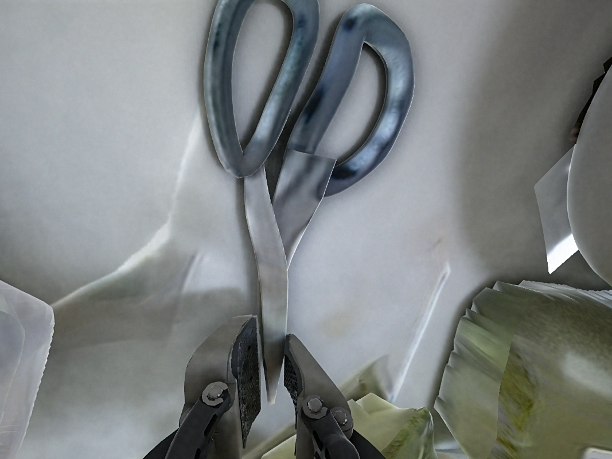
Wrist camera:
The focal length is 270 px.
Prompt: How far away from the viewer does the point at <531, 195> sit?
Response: about 164 millimeters

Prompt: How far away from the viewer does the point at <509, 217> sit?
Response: about 166 millimeters

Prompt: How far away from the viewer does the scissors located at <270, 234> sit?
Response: about 116 millimeters

